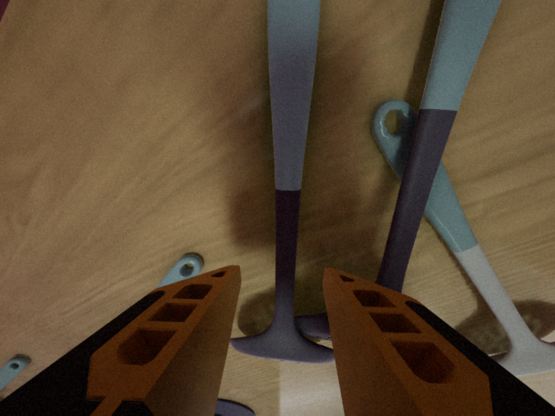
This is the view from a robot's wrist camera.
* **the skimmer seen at (287, 33) depth from viewpoint:** 7.8 cm
* **depth to the spot at (417, 162):** 8.6 cm
* **range to the spot at (442, 95):** 7.7 cm
* **depth reading for the spot at (411, 183):** 8.9 cm
* **measured depth of the spot at (261, 337):** 13.5 cm
